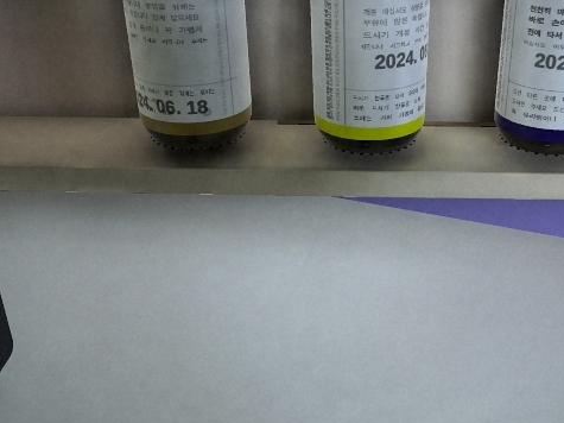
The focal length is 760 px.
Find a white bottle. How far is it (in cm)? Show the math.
Pixel: (380, 54)
Endpoints: (312, 77), (425, 77)
Apparent span = 425 - 312 = 113 px
Real span ≈ 2.4 cm
Depth = focal length * real span / apparent span = 760 * 2.4 / 113 = 16.1 cm
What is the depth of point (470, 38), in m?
0.171
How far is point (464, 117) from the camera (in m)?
0.180
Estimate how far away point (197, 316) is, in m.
0.214
